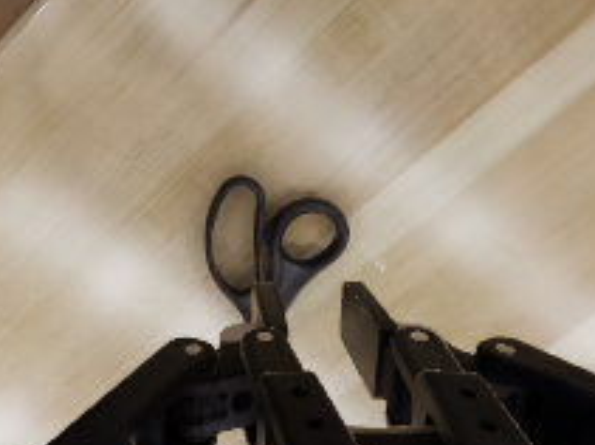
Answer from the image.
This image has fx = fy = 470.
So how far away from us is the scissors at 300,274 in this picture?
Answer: 24.3 cm
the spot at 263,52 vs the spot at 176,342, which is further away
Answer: the spot at 263,52
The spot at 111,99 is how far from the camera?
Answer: 21.0 cm
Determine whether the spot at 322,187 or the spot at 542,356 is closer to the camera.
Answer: the spot at 542,356
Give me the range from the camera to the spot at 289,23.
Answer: 21.8 cm
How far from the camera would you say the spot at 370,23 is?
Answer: 22.6 cm
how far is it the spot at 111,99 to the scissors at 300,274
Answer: 12.6 cm
